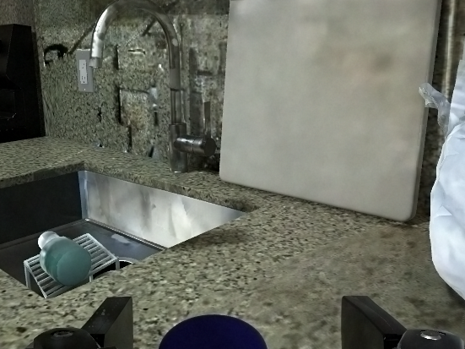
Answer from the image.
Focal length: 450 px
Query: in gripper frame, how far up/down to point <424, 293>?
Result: You'd move 7.3cm down.
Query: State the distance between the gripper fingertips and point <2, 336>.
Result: Around 36.0cm to point <2, 336>.
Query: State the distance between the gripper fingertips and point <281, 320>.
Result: Around 31.8cm to point <281, 320>.
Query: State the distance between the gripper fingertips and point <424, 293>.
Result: Around 41.3cm to point <424, 293>.
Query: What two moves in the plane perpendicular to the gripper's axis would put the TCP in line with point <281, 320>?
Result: Move 6.0cm to the right and 8.8cm down.
